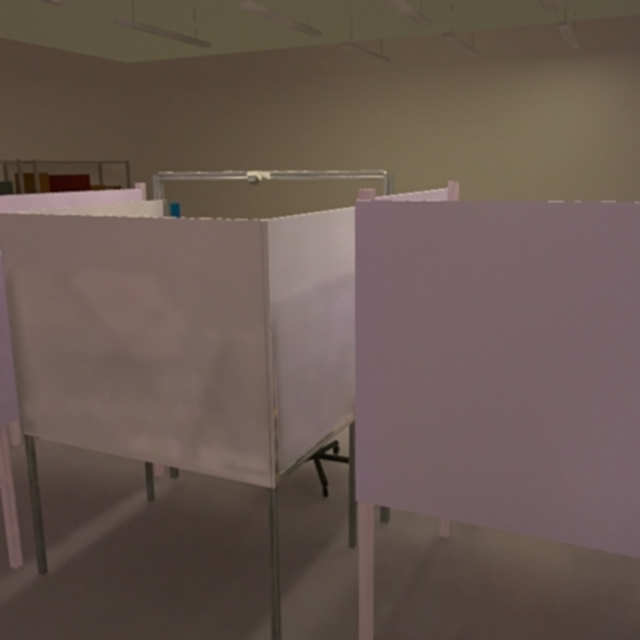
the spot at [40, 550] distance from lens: 3.07 m
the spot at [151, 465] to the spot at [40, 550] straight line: 0.79 m
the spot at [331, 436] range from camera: 2.89 m
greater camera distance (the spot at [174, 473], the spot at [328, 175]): the spot at [174, 473]
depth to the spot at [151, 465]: 3.75 m
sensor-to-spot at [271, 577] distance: 2.55 m
